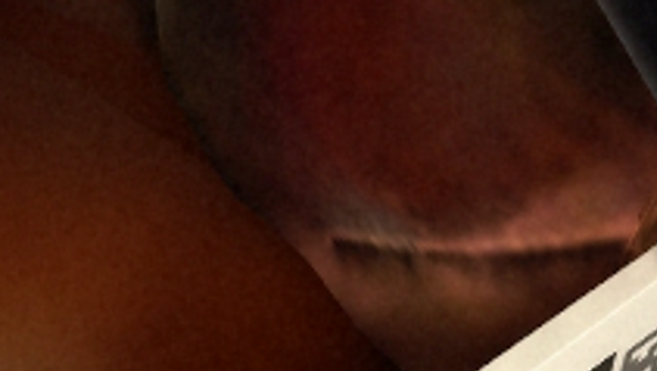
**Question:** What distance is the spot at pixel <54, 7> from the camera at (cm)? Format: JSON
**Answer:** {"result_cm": 25.5}

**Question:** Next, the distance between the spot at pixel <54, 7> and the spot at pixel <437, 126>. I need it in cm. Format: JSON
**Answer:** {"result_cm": 11.8}

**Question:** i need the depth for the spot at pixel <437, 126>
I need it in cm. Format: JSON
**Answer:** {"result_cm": 17.4}

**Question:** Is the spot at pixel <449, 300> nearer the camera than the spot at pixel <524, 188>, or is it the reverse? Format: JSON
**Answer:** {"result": "spot at pixel <524, 188>"}

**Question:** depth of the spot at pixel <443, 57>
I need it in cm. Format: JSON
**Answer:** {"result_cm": 17.0}

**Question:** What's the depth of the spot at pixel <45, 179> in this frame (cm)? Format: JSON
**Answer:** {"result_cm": 22.6}

